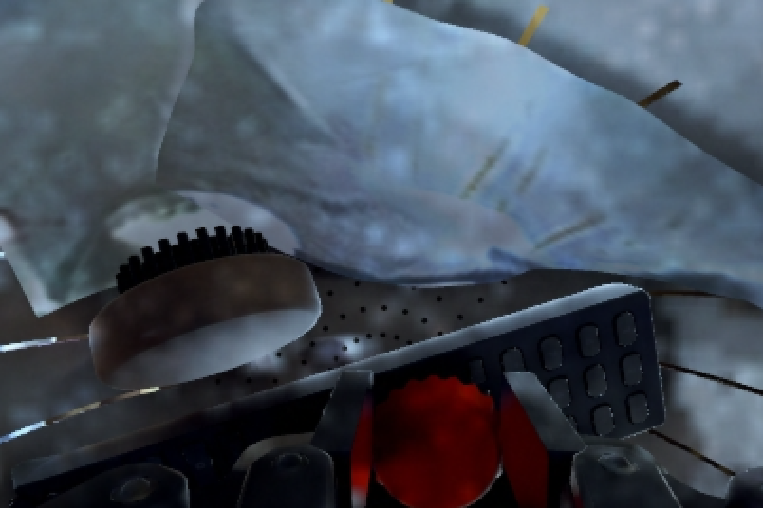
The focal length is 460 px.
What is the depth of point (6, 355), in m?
0.118
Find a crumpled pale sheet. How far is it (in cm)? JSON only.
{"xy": [279, 105], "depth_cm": 9.9}
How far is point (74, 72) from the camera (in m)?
0.078
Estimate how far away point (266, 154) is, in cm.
11.3
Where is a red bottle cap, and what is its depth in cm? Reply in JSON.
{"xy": [426, 453], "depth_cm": 10.5}
